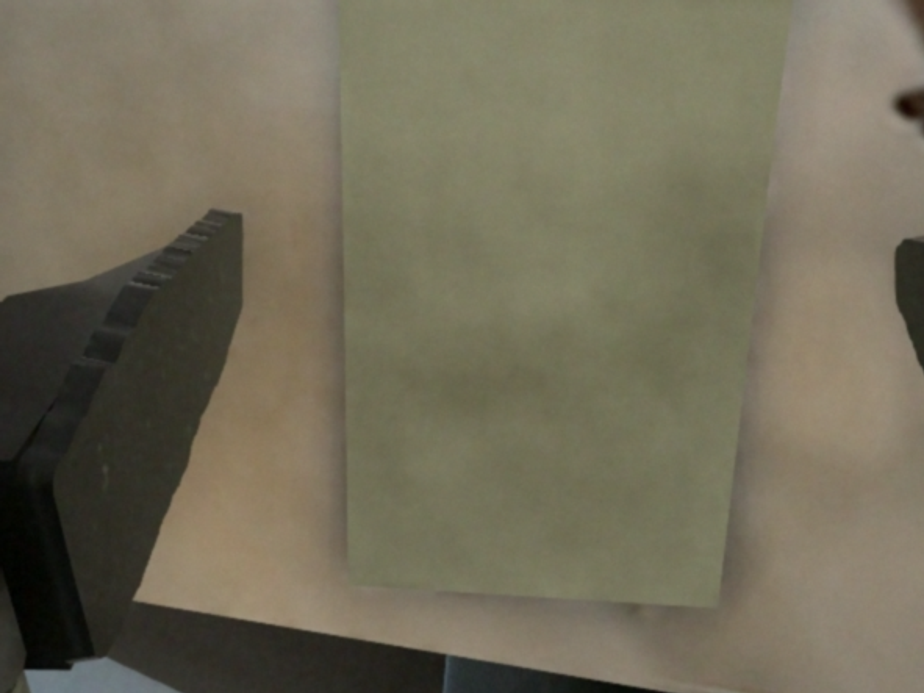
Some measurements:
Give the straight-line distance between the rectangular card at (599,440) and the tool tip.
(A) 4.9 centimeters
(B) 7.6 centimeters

A

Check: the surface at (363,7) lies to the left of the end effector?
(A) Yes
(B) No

A

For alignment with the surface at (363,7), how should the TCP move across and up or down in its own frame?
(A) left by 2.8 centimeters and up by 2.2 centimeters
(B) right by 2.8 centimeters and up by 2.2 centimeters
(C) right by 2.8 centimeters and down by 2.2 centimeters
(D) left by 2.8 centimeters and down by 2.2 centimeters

A

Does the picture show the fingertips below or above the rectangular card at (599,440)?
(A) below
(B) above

B

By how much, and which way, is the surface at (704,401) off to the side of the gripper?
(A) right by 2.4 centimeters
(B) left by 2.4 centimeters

A

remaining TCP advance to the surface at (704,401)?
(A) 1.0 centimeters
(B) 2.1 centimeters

B

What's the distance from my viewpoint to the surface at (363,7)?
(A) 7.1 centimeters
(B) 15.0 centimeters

B

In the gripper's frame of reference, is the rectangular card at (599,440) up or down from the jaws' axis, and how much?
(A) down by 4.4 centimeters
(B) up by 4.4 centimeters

A

